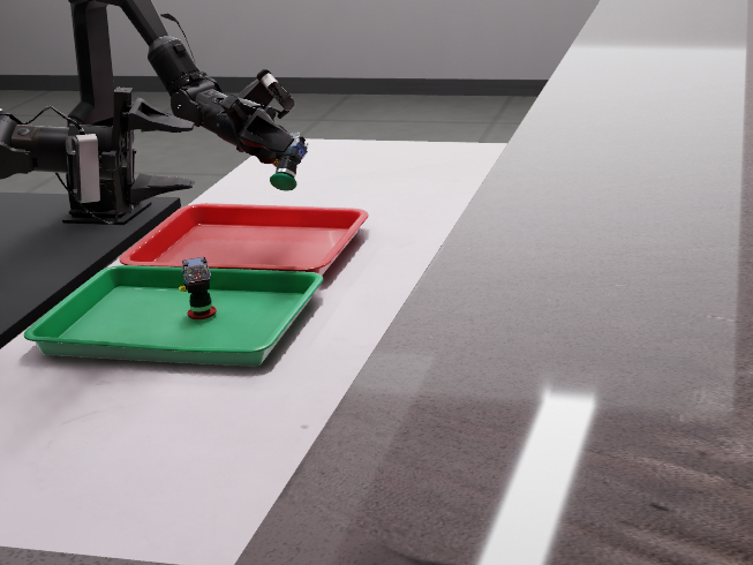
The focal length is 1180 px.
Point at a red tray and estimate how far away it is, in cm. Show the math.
Position in the image: (285, 241)
Opposite edges: (148, 234), (349, 242)
Size in pixels = √((349 − 148)² + (242 − 234)²) = 201 px
Physical size ≈ 31.8 cm
Depth = focal length × physical size ÷ size in pixels = 1180 × 31.8 ÷ 201 = 186.7 cm
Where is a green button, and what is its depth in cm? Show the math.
Position in the image: (296, 150)
Opposite edges: (279, 190), (298, 132)
Size in pixels = √((298 − 279)² + (190 − 132)²) = 61 px
Physical size ≈ 8.5 cm
Depth = focal length × physical size ÷ size in pixels = 1180 × 8.5 ÷ 61 = 164.4 cm
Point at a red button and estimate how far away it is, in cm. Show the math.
Position in the image: (195, 284)
Opposite edges: (191, 258), (200, 319)
Size in pixels = √((200 − 191)² + (319 − 258)²) = 62 px
Physical size ≈ 8.1 cm
Depth = focal length × physical size ÷ size in pixels = 1180 × 8.1 ÷ 62 = 154.2 cm
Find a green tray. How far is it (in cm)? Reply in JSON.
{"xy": [153, 328], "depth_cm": 154.8}
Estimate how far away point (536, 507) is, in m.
0.975
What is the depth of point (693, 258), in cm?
147.1
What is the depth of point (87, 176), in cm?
136.5
